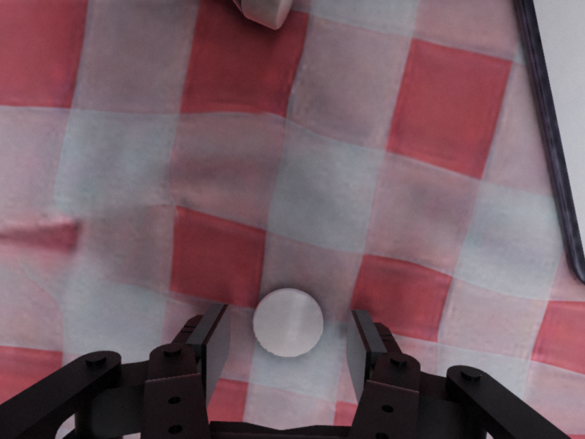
Does reaching the surface at 393,144 mean moving the hand left or right? Right for the surface at 393,144.
How far vertically does the surface at 97,212 sit from the gripper's forward line, in the gripper's own frame? The surface at 97,212 is 4.6 cm up.
Tell me the horizontal and vertical moves to align the end effector with the surface at 14,36. Adjust 10.6 cm to the left and 11.5 cm up.
Do we move right or left to line up with the surface at 97,212? The answer is left.
How much reach is still needed along the approach axis to get level with the white round disc? The white round disc is 0.7 cm ahead.
How far do I need to slide sideways to line up with the white round disc? 0.4 cm to the right to line up with the white round disc.
How far forward must the end effector still travel before its fingertips draw level with the surface at 14,36? 1.5 cm from the fingertips.
